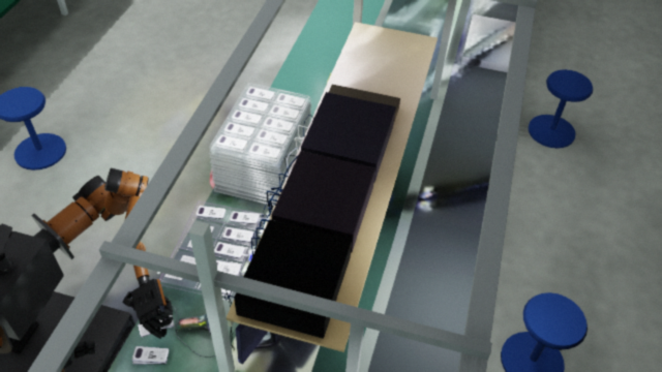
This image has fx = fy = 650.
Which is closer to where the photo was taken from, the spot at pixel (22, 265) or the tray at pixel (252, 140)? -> The spot at pixel (22, 265).
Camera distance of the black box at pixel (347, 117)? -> Approx. 289 cm.
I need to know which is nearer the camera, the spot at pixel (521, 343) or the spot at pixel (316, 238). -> The spot at pixel (316, 238).
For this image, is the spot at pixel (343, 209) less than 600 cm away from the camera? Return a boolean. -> True
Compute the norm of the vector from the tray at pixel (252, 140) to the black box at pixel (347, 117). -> Approx. 52 cm.
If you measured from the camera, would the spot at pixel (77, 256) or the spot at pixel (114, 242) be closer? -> The spot at pixel (114, 242).
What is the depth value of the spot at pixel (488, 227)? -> Approx. 230 cm.
